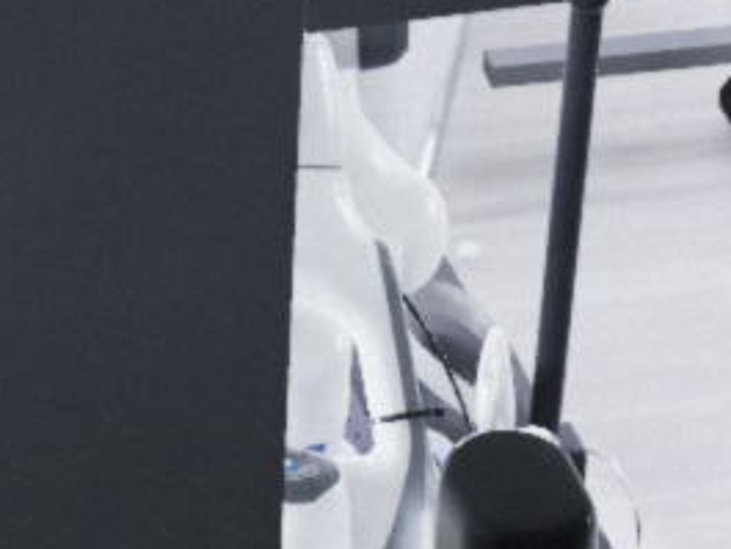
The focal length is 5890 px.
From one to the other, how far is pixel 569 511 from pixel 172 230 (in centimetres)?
40.3

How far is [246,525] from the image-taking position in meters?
3.722

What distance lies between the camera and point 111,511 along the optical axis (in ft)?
12.089

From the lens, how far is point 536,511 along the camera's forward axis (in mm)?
3833

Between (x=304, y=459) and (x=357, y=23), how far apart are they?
0.776 metres

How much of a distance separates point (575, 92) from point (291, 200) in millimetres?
1344

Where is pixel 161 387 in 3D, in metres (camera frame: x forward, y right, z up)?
(3.641, -0.126, -0.070)

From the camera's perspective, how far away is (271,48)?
352.1cm

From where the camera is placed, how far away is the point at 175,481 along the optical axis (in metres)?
3.686

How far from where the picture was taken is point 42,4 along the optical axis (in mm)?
3455

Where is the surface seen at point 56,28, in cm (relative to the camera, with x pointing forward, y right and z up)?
(346.8, -18.2, 14.5)

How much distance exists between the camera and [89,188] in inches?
139.37

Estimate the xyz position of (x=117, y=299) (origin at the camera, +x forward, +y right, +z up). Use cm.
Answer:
(359.3, -15.2, -1.5)

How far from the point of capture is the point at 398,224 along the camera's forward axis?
15.241 ft

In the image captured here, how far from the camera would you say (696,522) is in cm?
629.5
